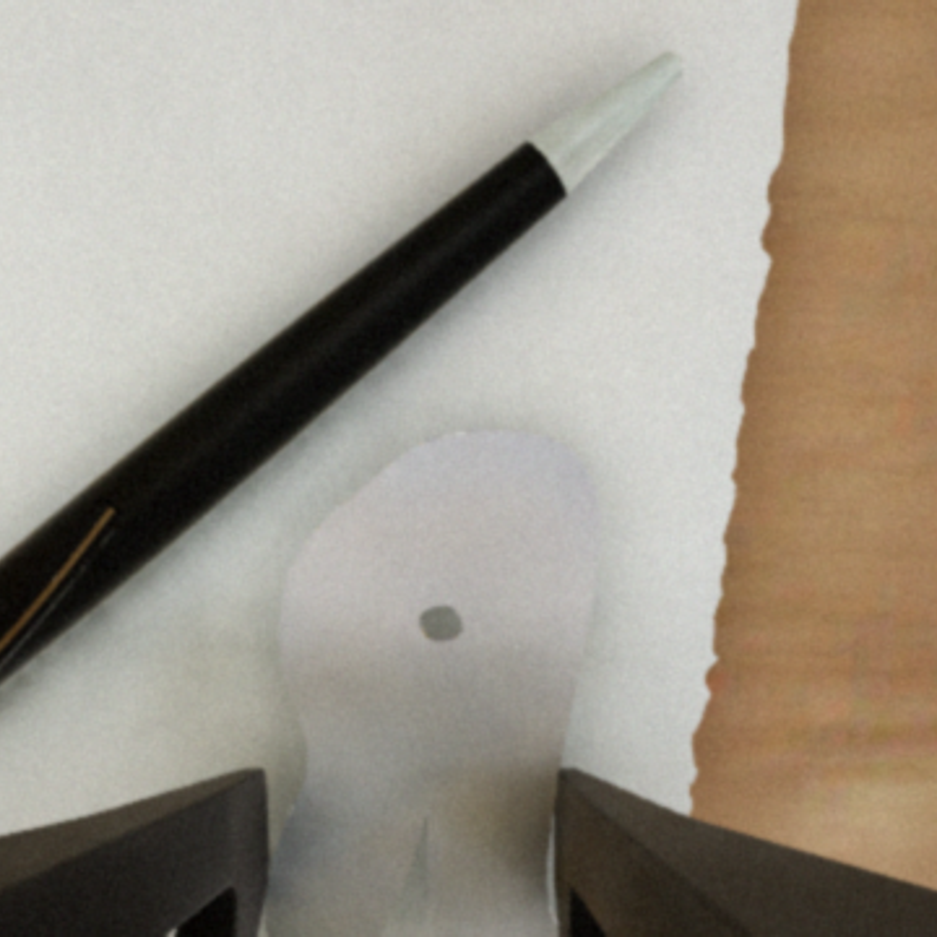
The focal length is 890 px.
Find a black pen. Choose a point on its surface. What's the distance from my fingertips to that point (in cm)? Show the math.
Where the fingertips would meet: at (411, 820), depth: about 10.6 cm
Black pen: at (16, 636), depth: about 10.4 cm
Forward = object depth - fingertip depth = 10.4 - 10.6 = -0.2 cm
Right of the fingertips: about -4.6 cm
Down from the fingertips: about -2.2 cm
Distance = sqrt(forward^2 + right^2 + down^2) = sqrt((-0.2)^2 + (-4.6)^2 + (-2.2)^2) = 5.1 cm
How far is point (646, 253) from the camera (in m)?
0.11
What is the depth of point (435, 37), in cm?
10.7
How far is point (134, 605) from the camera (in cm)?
11.9
